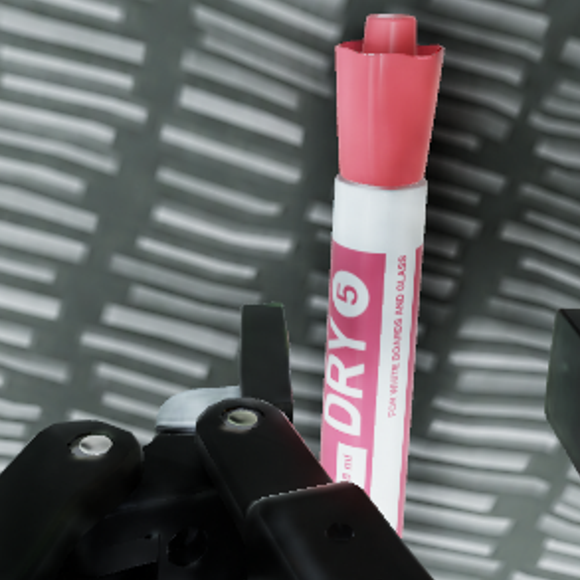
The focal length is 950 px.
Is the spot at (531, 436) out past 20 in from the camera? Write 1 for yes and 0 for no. 0
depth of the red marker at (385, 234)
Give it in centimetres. 16.7 cm
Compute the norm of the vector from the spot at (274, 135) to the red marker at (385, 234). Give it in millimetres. 29 mm
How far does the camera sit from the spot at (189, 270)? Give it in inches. 7.3 in
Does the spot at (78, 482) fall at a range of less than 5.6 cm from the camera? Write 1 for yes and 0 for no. 0
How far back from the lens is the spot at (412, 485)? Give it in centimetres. 20.9 cm
